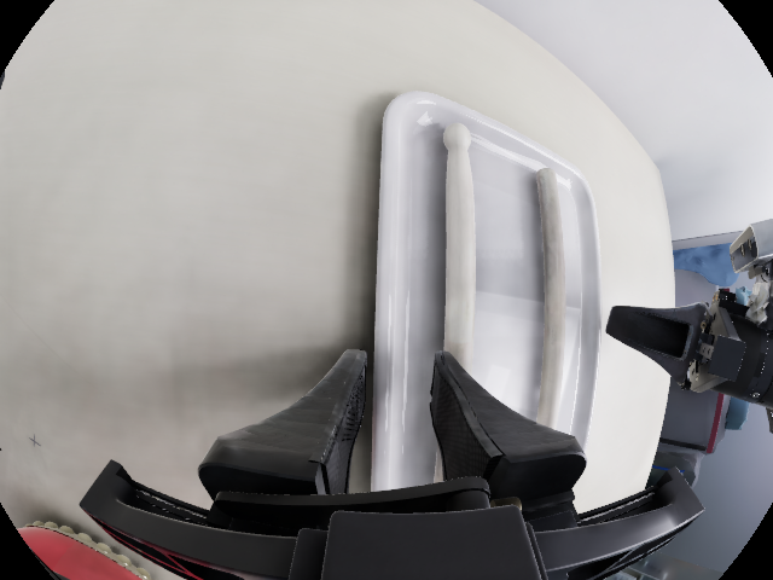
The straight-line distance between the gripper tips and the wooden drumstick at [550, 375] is 10.9 cm.
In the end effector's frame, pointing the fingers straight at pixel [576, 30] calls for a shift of 19.5 cm right and 26.7 cm up.
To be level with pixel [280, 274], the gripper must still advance 1.4 cm.
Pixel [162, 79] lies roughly 18.3 cm from the fingertips.
